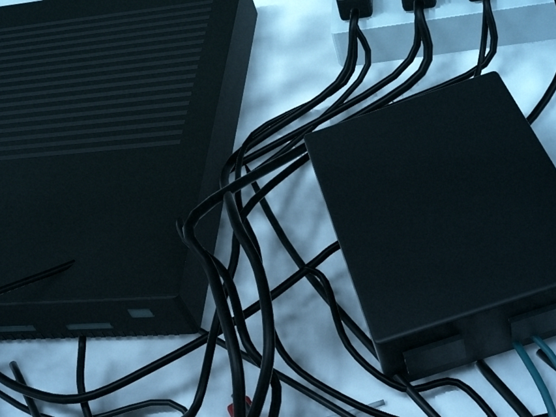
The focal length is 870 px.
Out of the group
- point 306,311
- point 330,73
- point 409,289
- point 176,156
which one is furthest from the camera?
point 330,73

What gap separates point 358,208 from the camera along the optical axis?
495 millimetres

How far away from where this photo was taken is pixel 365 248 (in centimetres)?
47.6

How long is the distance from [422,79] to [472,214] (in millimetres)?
174

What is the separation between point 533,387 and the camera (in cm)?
45.7

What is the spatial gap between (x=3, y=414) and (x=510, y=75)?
40.0 centimetres

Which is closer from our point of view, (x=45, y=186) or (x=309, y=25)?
(x=45, y=186)

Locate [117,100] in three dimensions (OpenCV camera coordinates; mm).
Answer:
(-114, -77, 613)

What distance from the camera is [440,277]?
1.485 ft

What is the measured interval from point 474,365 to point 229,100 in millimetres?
259

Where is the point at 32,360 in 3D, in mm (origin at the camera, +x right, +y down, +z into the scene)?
(-156, 96, 546)

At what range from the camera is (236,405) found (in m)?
0.441

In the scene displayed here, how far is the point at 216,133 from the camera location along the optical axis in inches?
22.83

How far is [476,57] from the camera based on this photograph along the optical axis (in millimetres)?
618

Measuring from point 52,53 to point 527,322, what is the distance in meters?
0.415

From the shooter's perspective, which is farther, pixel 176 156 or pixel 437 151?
pixel 176 156

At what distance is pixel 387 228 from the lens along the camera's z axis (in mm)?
481
